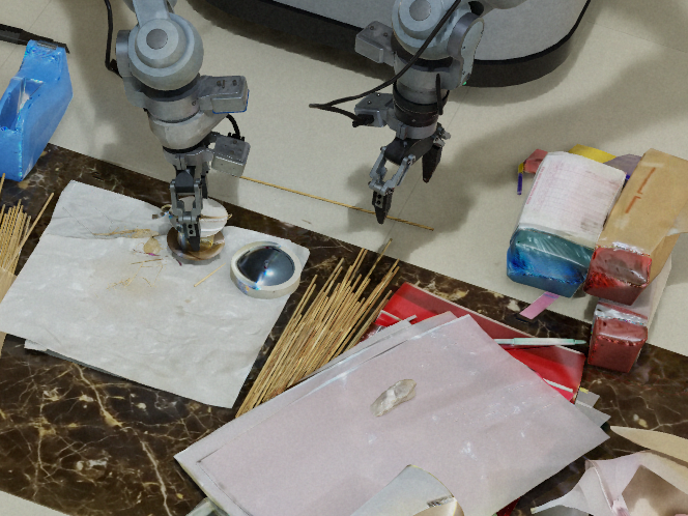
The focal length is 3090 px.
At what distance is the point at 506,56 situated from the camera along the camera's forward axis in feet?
13.889

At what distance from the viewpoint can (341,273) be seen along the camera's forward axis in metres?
4.043

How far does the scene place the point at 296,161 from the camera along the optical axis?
4.195 metres

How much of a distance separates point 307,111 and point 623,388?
25.22 inches

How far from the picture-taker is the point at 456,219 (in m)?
4.144

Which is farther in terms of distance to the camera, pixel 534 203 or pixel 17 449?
pixel 534 203

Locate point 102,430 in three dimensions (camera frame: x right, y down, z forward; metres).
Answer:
(-0.298, 0.212, 3.792)

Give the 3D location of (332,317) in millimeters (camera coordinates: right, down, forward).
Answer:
(-15, 77, 3970)

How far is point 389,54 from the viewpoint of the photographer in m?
3.726

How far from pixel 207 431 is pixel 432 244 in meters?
0.471

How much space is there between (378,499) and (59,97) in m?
0.876

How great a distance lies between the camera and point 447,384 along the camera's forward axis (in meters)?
3.869

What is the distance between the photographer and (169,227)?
4.067 m

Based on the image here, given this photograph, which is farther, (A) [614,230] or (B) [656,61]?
(B) [656,61]

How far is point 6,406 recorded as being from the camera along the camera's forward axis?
3.803m

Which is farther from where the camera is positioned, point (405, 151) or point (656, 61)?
point (656, 61)

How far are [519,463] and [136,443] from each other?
470mm
